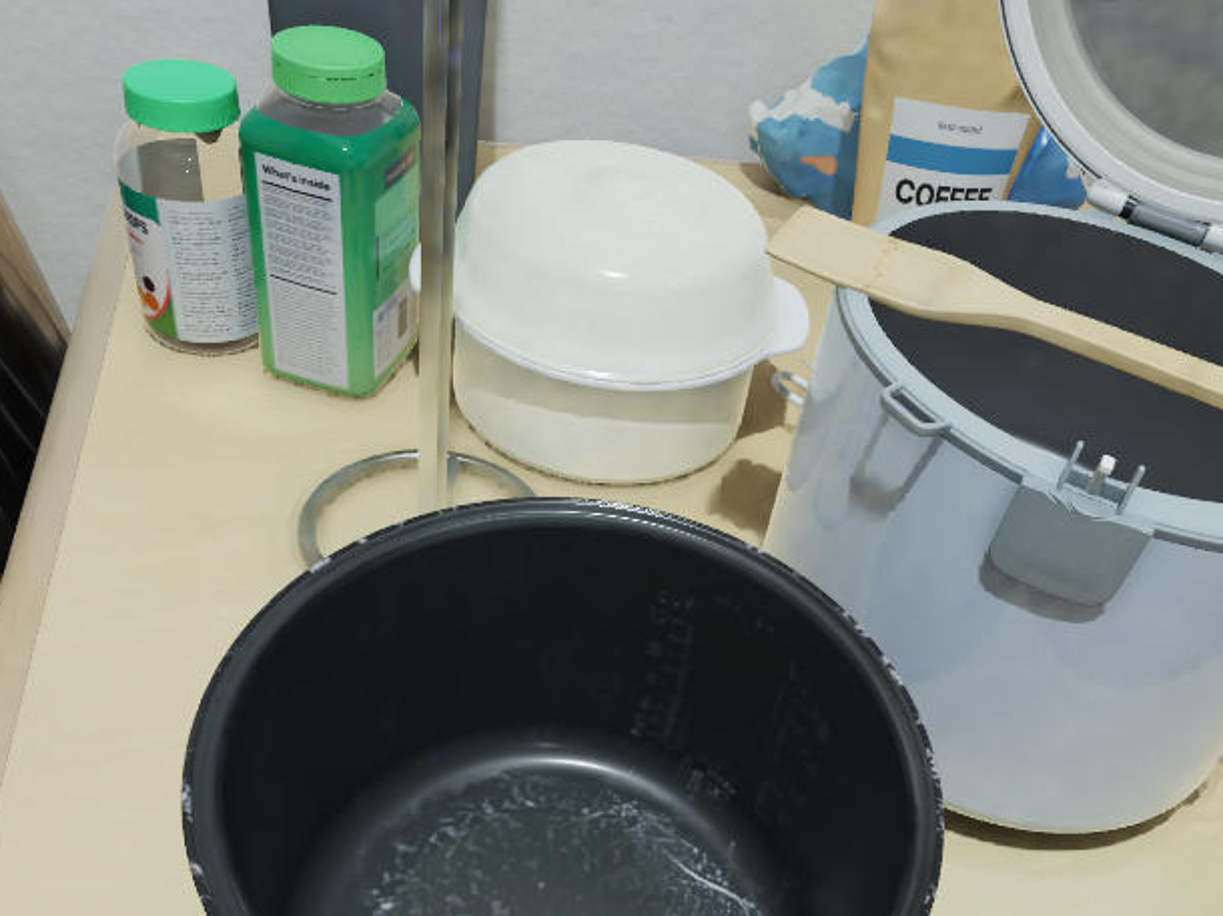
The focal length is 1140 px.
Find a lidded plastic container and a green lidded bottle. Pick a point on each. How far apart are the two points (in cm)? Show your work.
Lidded plastic container: pixel (572, 423), depth ≈ 65.1 cm
Green lidded bottle: pixel (365, 163), depth ≈ 60.4 cm
Gap in the image plane ≈ 16.9 cm
Depth gap = 65.1 − 60.4 = 4.7 cm
Straight-line distance = √(gap in the image plane² + depth gap²) = √(16.9² + 4.7²) = 17.5 cm
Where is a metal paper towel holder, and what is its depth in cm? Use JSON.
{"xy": [436, 287], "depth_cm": 50.6}
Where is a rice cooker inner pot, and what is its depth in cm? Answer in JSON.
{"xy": [704, 810], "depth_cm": 51.7}
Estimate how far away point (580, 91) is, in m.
1.008
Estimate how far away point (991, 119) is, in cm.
86.4
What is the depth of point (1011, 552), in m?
0.424
